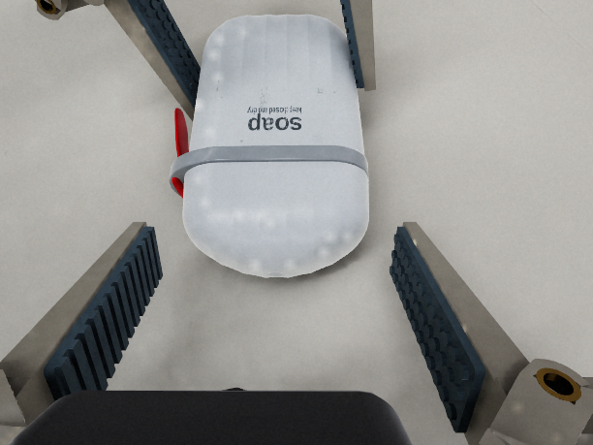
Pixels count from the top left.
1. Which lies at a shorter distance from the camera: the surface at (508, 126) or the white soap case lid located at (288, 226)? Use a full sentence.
The surface at (508, 126) and the white soap case lid located at (288, 226) differ in depth, and the closer of them is the white soap case lid located at (288, 226).
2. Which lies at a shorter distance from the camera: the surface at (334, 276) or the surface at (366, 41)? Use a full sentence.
The surface at (334, 276) and the surface at (366, 41) differ in depth, and the closer of them is the surface at (366, 41).
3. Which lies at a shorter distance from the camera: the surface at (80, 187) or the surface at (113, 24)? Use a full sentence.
The surface at (80, 187) and the surface at (113, 24) differ in depth, and the closer of them is the surface at (80, 187).
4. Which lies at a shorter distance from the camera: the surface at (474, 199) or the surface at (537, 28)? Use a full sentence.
The surface at (474, 199) and the surface at (537, 28) differ in depth, and the closer of them is the surface at (474, 199).
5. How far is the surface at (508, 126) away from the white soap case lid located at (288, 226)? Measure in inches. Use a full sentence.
The 3D distance between the surface at (508, 126) and the white soap case lid located at (288, 226) comes to 5.1 in.
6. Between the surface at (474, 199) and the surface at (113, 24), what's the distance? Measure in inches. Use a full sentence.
The straight-line distance between the surface at (474, 199) and the surface at (113, 24) is 8.1 in.
